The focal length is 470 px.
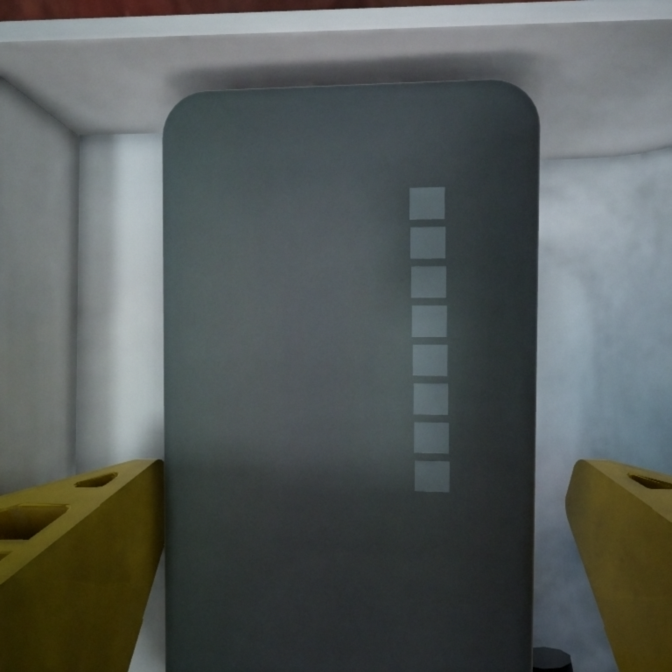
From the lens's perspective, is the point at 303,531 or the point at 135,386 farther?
the point at 135,386

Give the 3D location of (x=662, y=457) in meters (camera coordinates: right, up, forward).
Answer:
(0.086, -0.032, 0.123)

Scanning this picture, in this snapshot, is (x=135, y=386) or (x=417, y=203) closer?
(x=417, y=203)

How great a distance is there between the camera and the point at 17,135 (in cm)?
9.5

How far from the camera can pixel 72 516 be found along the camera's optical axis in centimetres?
6.9

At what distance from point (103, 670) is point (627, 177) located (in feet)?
0.533

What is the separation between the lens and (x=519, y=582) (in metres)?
0.083

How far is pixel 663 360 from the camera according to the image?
0.126 m

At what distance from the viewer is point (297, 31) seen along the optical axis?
0.079 metres

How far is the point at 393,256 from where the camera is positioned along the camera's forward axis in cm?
8.4

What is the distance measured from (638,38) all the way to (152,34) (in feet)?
0.273

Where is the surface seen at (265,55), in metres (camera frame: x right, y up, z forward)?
(-0.013, 0.051, 0.084)

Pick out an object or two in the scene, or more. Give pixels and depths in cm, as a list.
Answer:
- dark grey power bank [363, 227]: 8.4 cm

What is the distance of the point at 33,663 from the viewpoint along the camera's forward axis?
0.192 feet

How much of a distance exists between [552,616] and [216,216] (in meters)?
0.145

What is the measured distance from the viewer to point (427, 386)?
8.4 cm

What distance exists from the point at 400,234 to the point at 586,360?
0.092m

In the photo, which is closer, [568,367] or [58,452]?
[58,452]
